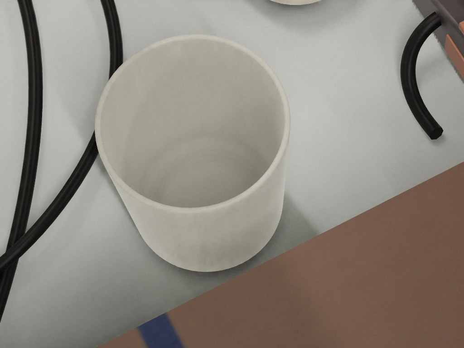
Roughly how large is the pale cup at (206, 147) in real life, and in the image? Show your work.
Actual size ~ 6.1 cm
Opposite edges: (119, 194), (288, 104)
Apparent size = sqrt((288 - 119)**2 + (194 - 104)**2) = 191 px
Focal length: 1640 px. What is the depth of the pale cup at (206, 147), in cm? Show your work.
Distance = focal length * actual size / apparent size = 1640 * 6.1 / 191 = 52.4 cm
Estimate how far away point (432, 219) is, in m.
0.507
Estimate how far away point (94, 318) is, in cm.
58.5
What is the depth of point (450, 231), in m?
0.505
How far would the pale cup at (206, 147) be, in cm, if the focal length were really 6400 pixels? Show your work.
Distance = focal length * actual size / apparent size = 6400 * 6.1 / 191 = 204.4 cm
